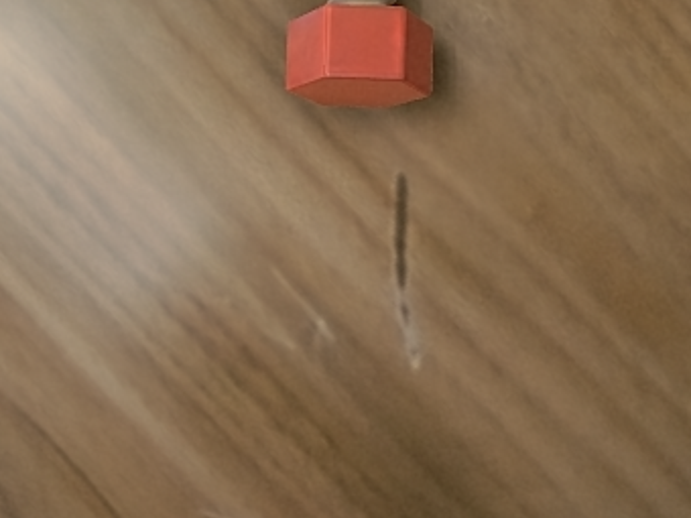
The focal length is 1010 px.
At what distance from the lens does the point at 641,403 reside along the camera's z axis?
202 mm

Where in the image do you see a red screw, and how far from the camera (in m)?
[340, 51], 0.165 m

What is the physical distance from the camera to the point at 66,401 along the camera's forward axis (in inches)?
7.69

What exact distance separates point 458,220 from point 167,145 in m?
0.057

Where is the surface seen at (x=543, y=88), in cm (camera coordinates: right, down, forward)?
(3.7, -3.2, 19.1)

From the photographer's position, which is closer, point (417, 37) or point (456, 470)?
point (417, 37)

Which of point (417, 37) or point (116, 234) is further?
point (116, 234)

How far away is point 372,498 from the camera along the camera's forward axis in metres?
0.202

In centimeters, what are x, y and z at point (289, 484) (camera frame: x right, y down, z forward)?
(-1.1, 4.5, 20.1)

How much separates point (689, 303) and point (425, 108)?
0.064 metres

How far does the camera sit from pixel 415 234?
194mm

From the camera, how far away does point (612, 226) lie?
0.196m

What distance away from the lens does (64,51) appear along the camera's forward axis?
0.184 meters

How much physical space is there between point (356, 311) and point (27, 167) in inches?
2.68

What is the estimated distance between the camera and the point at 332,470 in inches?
7.91

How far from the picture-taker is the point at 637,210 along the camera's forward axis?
19.6cm

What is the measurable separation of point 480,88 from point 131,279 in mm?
75

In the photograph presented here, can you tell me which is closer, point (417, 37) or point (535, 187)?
point (417, 37)
